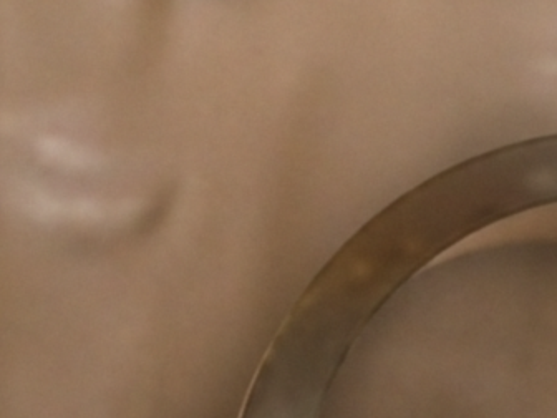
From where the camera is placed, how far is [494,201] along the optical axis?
0.111 meters

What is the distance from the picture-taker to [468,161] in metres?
0.112

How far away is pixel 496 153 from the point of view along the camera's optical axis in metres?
0.113

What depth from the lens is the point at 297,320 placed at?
0.108m

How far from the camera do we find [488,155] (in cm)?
11.3

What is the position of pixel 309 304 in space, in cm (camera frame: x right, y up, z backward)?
(0.3, -1.1, -10.8)

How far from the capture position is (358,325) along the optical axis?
108 mm

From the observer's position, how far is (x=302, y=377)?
0.106 meters

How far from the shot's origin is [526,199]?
112 mm

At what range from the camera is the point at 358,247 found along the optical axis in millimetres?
110

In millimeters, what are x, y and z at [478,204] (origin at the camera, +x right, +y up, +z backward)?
(23, 1, -111)
